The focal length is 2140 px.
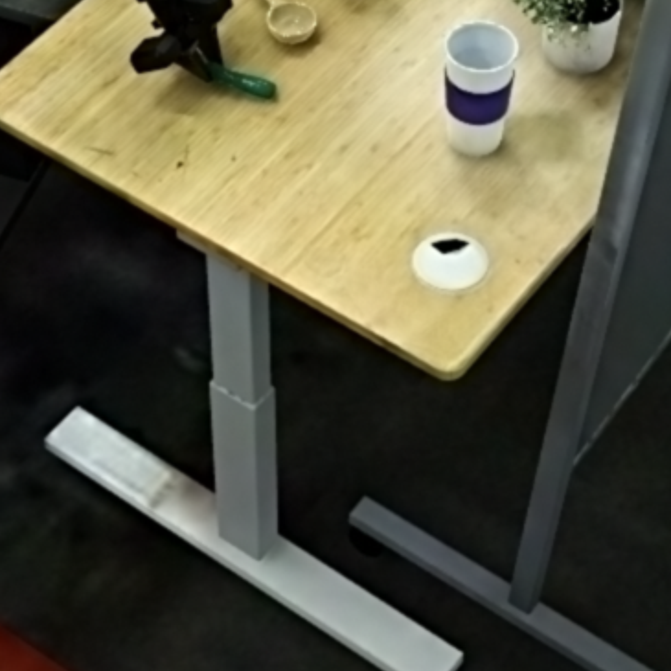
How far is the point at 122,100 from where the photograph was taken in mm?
2757

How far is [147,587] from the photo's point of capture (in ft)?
10.704

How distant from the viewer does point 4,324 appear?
357.7 cm

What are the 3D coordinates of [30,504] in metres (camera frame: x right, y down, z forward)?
(-0.478, 0.265, 3.353)

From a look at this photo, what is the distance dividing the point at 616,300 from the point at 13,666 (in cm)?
110.7

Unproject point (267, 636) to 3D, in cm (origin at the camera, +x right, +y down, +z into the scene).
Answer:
(-10.2, 44.8, 321.2)

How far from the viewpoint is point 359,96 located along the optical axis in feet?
9.069

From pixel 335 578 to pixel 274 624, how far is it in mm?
114

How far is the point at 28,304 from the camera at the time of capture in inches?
141.92

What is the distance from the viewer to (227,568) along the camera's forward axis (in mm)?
3285

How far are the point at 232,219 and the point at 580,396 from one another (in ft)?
1.597

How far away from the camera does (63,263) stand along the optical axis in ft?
12.012

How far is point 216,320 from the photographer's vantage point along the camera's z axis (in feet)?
9.378

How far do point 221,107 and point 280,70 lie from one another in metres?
0.101

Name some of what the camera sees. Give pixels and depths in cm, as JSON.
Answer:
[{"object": "white cup", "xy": [480, 113], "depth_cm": 262.7}, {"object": "green plant", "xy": [578, 22], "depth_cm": 272.4}, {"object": "beige spoon", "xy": [282, 11], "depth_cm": 283.9}]
